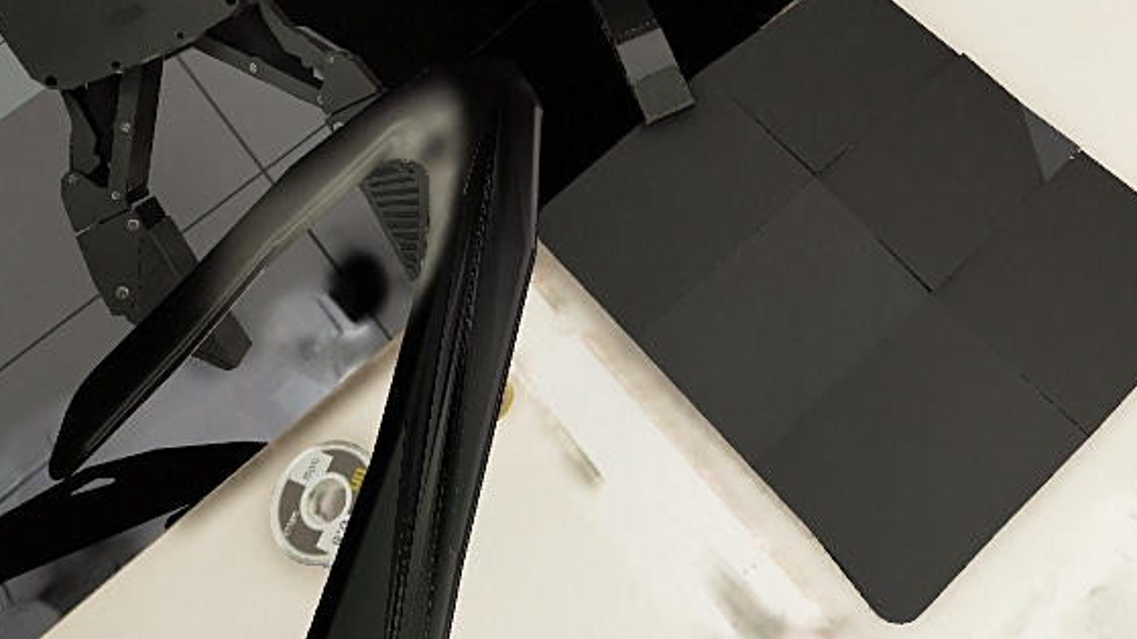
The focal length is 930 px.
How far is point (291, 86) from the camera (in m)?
0.360
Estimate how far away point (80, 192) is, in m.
0.355
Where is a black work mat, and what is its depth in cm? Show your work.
Location: (812, 326)
Opposite edges: (715, 429), (1024, 104)
Size in pixels = sqrt((1024 - 715)^2 + (429 - 104)^2) = 448 px
True size: about 24.5 cm
Depth = focal length * true size / size in pixels = 930 * 24.5 / 448 = 50.9 cm
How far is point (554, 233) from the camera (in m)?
0.490
